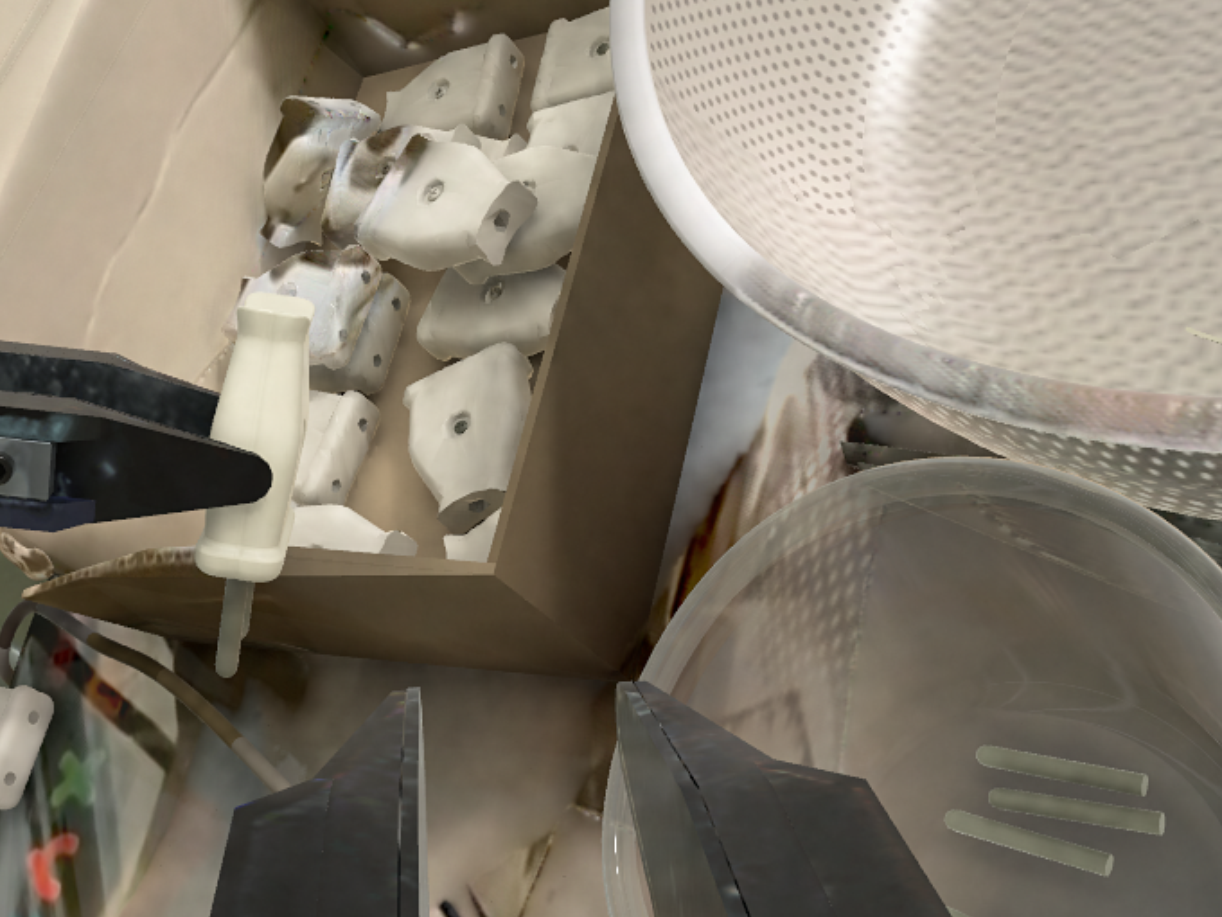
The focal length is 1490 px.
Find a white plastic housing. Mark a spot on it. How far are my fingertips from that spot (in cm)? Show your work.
Where the fingertips would meet: at (518, 710), depth ≈ 13.6 cm
White plastic housing: at (259, 373), depth ≈ 25.4 cm
Ahead = object depth - fingertip depth = 25.4 - 13.6 = 11.8 cm
Right of the fingertips ≈ -3.5 cm
Down from the fingertips ≈ -3.8 cm
Total distance = √(ahead² + right² + down²) = √(11.8² + (-3.5)² + (-3.8)²) = 12.9 cm
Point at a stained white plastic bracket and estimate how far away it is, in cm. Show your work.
Position in the image: (421, 193)
Edges: (412, 265), (485, 156)
Size in pixels = √((485 - 412)² + (265 - 156)²) = 131 px
Physical size ≈ 3.5 cm
Distance from the camera = focal length · physical size / size in pixels = 1490 · 3.5 / 131 = 39.8 cm
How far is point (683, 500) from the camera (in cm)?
36.5
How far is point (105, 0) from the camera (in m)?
0.45
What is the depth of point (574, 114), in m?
0.43
